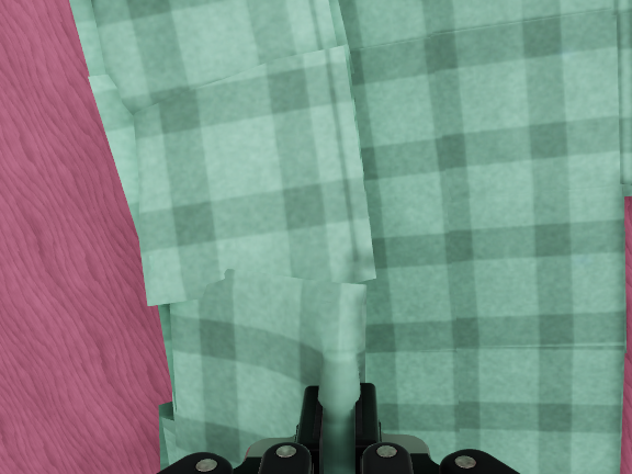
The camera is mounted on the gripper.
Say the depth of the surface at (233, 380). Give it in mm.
Approximately 234mm
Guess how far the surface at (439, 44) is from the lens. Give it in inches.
Approximately 10.2in
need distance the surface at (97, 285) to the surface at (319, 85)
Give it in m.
Approximately 0.170m
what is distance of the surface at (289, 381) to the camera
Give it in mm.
Approximately 218mm
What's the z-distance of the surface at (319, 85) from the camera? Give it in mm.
Approximately 224mm
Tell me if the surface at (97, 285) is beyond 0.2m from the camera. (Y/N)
Y
